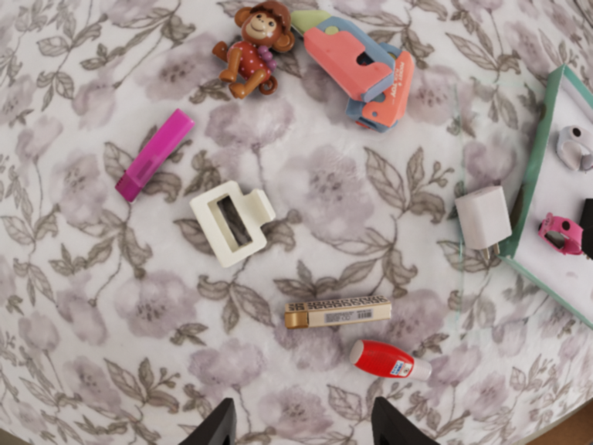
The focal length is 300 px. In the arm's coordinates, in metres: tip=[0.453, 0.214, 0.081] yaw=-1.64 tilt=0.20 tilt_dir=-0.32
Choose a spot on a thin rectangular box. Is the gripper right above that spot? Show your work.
Thin rectangular box: pixel (357, 313)
Where the gripper would land: (292, 314)
Error right in the picture ≈ 0.047 m
Error up in the picture ≈ 0.000 m
Picture right, in the arm's axes = (cos(yaw), sin(yaw)) = (cos(-1.64), sin(-1.64)) = (-0.069, -0.998)
Picture up, in the arm's axes = (-sin(yaw), cos(yaw)) = (0.998, -0.069)
Move = error right × picture right + error up × picture up = 0.047 × (-0.069, -0.998) + 0.000 × (0.998, -0.069) = (-0.003, -0.047) m
New position = tip + move = (0.453, 0.214) + (-0.003, -0.047) = (0.450, 0.167) m
Distance to move = √((-0.003)² + (-0.047)²) = 0.047 m
Lined up (within 0.02 m)? 0.047 ≥ 0.02, so no
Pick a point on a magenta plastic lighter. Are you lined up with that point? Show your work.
Magenta plastic lighter: pixel (146, 160)
Where the gripper would land: (292, 314)
Error right in the picture ≈ -0.113 m
Error up in the picture ≈ 0.115 m
Picture right, in the arm's axes = (cos(yaw), sin(yaw)) = (cos(-1.64), sin(-1.64)) = (-0.069, -0.998)
Picture up, in the arm's axes = (-sin(yaw), cos(yaw)) = (0.998, -0.069)
Move = error right × picture right + error up × picture up = -0.113 × (-0.069, -0.998) + 0.115 × (0.998, -0.069) = (0.123, 0.105) m
New position = tip + move = (0.453, 0.214) + (0.123, 0.105) = (0.576, 0.319) m
Distance to move = √(0.123² + 0.105²) = 0.162 m
Lined up (within 0.02 m)? 0.162 ≥ 0.02, so no
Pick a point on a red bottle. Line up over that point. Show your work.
Red bottle: pixel (366, 360)
Where the gripper would land: (292, 314)
Error right in the picture ≈ 0.058 m
Error up in the picture ≈ -0.042 m
Picture right, in the arm's axes = (cos(yaw), sin(yaw)) = (cos(-1.64), sin(-1.64)) = (-0.069, -0.998)
Picture up, in the arm's axes = (-sin(yaw), cos(yaw)) = (0.998, -0.069)
Move = error right × picture right + error up × picture up = 0.058 × (-0.069, -0.998) + (-0.042) × (0.998, -0.069) = (-0.046, -0.055) m
New position = tip + move = (0.453, 0.214) + (-0.046, -0.055) = (0.407, 0.159) m
Distance to move = √((-0.046)² + (-0.055)²) = 0.072 m
Lined up already (within 0.02 m)? 0.072 ≥ 0.02, so no
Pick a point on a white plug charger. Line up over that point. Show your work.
White plug charger: pixel (476, 225)
Where the gripper would land: (292, 314)
Error right in the picture ≈ 0.145 m
Error up in the picture ≈ 0.066 m
Picture right, in the arm's axes = (cos(yaw), sin(yaw)) = (cos(-1.64), sin(-1.64)) = (-0.069, -0.998)
Picture up, in the arm's axes = (-sin(yaw), cos(yaw)) = (0.998, -0.069)
Move = error right × picture right + error up × picture up = 0.145 × (-0.069, -0.998) + 0.066 × (0.998, -0.069) = (0.056, -0.149) m
New position = tip + move = (0.453, 0.214) + (0.056, -0.149) = (0.509, 0.065) m
Distance to move = √(0.056² + (-0.149)²) = 0.159 m
Lined up already (within 0.02 m)? 0.159 ≥ 0.02, so no
